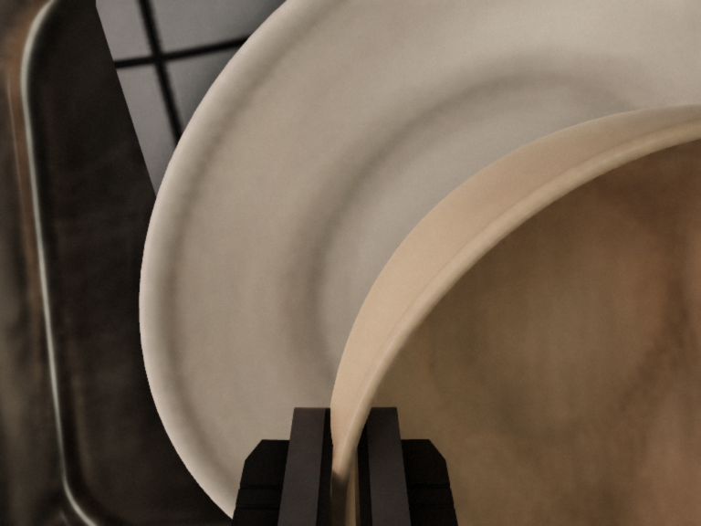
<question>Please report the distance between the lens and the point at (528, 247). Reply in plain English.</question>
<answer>Depth: 0.165 m.</answer>
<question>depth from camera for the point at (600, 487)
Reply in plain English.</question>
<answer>The point at (600, 487) sits about 0.183 m away.</answer>
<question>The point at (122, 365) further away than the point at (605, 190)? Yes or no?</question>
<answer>Yes</answer>
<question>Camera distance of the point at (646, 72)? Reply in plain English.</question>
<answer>It's roughly 0.176 m from the lens.</answer>
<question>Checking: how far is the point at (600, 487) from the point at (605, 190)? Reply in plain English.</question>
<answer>Estimated: 0.071 m.</answer>
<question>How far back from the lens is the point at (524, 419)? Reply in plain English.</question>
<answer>Looks like 0.183 m.</answer>
